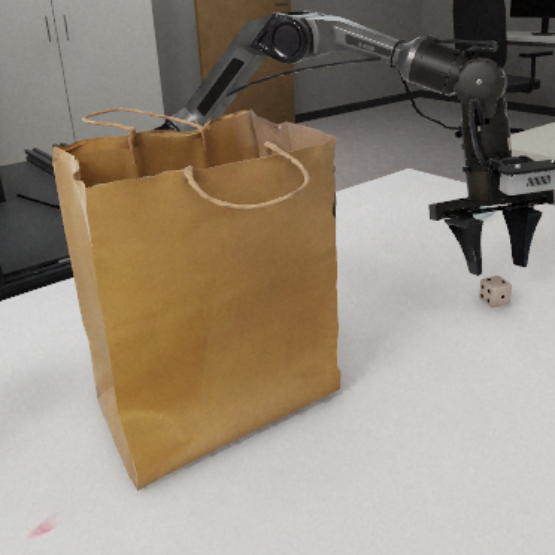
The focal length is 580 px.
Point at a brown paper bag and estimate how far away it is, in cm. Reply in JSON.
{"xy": [217, 294], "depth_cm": 46.3}
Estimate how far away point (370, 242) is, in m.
0.933
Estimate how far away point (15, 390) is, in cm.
60.5
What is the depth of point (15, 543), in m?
0.435
